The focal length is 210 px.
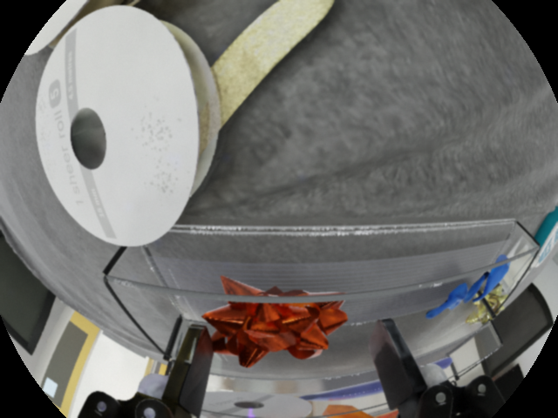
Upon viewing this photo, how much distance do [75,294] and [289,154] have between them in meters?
0.29

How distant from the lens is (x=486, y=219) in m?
0.08

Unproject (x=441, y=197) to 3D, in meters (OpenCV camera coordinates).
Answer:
(0.069, -0.005, 0.068)

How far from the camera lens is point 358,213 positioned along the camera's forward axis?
0.254 feet

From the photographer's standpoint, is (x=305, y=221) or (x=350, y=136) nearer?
(x=350, y=136)

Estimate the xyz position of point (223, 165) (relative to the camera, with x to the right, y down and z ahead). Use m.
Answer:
(-0.019, -0.015, 0.069)

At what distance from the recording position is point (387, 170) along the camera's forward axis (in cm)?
6.8

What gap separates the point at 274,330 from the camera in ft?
0.24

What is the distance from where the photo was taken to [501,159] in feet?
0.20

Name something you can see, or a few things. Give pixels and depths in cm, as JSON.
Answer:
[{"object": "white spool", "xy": [100, 86], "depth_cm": 3.4}]

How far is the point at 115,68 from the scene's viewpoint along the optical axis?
0.105 ft

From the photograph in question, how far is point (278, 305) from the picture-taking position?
0.07m

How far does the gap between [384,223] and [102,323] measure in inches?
13.25

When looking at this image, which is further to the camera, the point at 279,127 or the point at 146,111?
the point at 279,127

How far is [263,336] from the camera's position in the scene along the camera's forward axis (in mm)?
73

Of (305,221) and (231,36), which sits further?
(305,221)

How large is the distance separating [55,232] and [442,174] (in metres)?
0.25

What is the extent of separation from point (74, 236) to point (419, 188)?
19.9 cm
